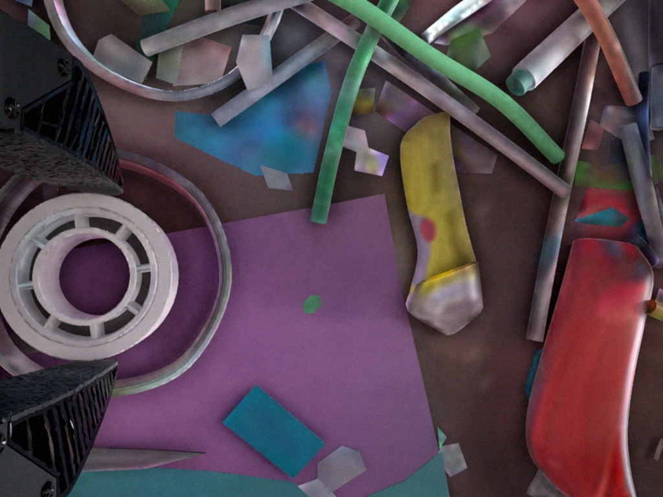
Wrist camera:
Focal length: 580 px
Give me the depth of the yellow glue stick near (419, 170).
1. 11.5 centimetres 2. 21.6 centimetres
2.
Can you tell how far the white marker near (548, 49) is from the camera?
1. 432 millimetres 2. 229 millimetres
2.
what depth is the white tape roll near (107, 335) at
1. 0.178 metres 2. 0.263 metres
1.
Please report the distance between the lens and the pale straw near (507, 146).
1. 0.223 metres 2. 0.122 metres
1.
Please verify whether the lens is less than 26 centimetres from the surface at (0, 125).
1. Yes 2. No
1.
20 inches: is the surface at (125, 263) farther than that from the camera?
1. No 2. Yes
1.
